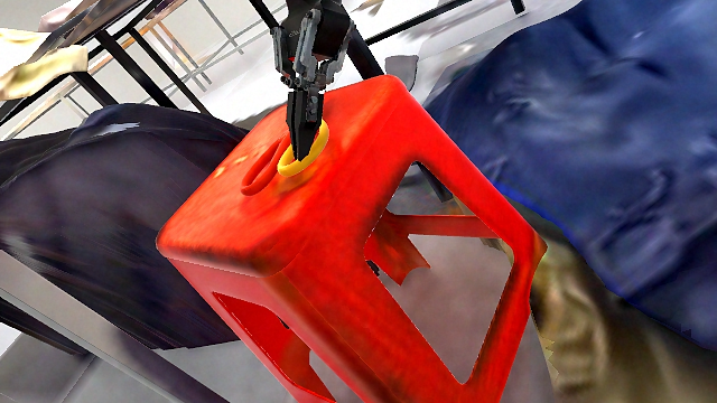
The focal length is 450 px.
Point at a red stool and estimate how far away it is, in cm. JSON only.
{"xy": [267, 256], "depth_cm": 37.0}
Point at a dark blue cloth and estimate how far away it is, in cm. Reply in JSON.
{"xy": [692, 284], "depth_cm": 48.9}
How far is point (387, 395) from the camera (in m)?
0.437
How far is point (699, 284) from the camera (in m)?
0.485
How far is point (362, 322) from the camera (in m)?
0.412
